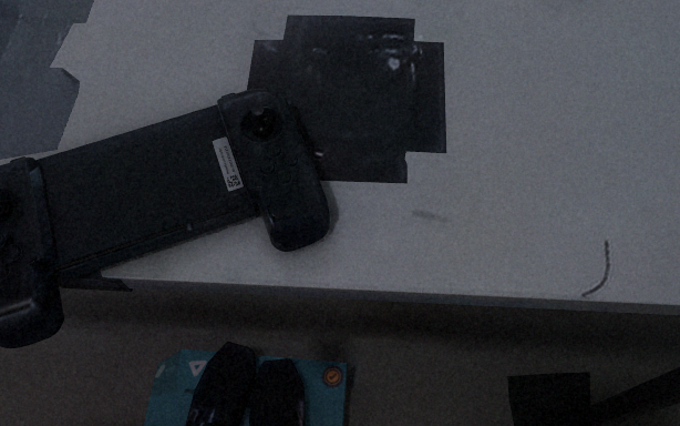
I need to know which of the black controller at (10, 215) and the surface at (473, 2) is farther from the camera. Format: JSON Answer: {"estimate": "surface at (473, 2)"}
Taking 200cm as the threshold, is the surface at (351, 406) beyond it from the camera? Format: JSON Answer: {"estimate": false}
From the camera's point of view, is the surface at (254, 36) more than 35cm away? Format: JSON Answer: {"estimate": true}
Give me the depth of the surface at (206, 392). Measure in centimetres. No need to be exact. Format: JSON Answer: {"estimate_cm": 105}
